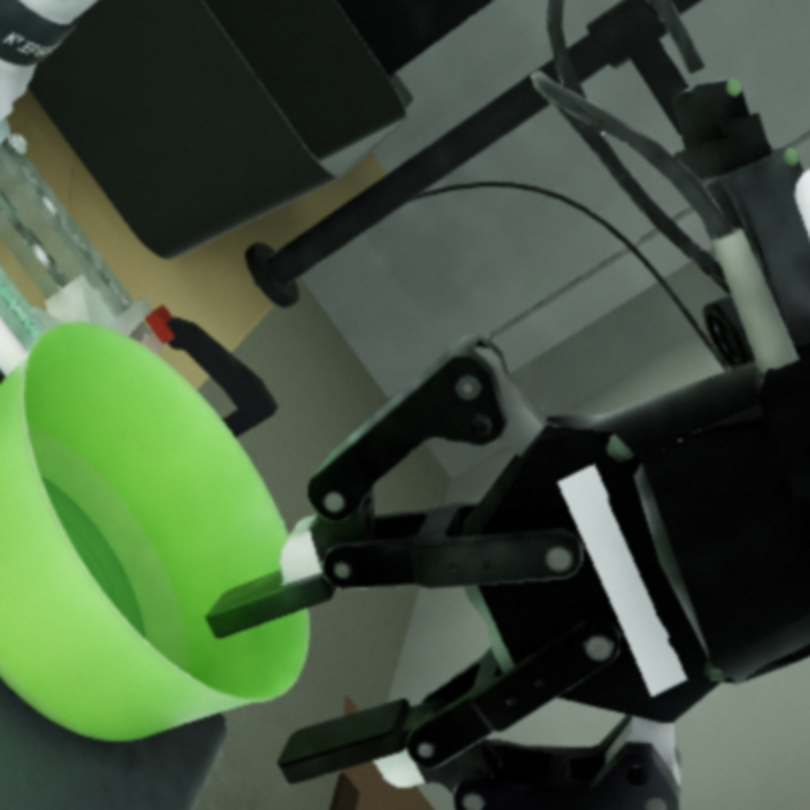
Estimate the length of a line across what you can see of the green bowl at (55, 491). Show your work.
Real size ~ 10.2 cm
Opposite edges: (4, 379), (213, 714)
Size in the image = sqrt((213 - 4)**2 + (714 - 379)**2) = 395 px
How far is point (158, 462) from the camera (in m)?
0.483
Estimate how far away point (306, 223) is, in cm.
163.2
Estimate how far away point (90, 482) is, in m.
0.484
